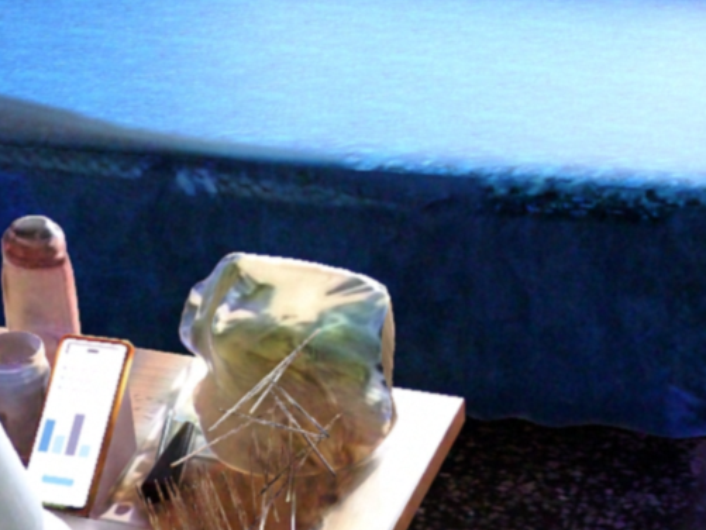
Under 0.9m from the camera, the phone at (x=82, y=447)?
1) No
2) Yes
1
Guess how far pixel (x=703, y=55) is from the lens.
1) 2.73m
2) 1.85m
1
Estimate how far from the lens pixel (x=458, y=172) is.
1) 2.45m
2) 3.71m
1
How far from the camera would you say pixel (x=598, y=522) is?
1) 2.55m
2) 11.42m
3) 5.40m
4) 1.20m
1
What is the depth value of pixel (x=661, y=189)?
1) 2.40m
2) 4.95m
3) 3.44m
1
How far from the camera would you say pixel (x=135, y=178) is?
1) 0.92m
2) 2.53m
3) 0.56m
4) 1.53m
2
